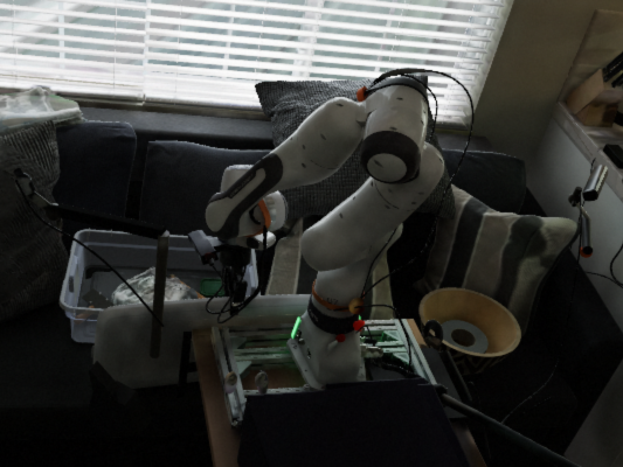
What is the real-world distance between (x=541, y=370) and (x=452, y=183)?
678mm

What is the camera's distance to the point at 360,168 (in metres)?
2.277

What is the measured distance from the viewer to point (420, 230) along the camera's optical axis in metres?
2.568

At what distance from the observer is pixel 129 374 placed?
1.921 m

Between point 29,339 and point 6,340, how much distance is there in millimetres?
62

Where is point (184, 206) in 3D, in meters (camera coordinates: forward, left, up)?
(2.375, 0.410, 0.088)

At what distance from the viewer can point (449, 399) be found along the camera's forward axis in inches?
66.23

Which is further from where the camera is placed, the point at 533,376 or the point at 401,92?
the point at 533,376

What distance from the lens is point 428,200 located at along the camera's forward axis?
90.81 inches

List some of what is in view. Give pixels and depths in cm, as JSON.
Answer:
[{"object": "knife block", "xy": [587, 107], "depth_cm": 265.3}, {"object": "knives", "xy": [607, 77], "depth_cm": 255.6}]

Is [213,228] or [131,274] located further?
[131,274]

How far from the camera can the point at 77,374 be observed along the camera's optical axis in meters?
2.008

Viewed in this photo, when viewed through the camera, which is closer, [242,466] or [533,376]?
[242,466]

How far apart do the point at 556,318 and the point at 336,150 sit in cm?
135.9

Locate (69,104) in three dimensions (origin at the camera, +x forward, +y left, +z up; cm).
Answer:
(228.3, 75.1, 40.1)

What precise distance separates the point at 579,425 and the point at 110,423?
1.574m

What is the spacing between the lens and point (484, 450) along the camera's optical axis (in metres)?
2.448

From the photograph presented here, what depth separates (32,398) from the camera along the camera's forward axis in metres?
1.917
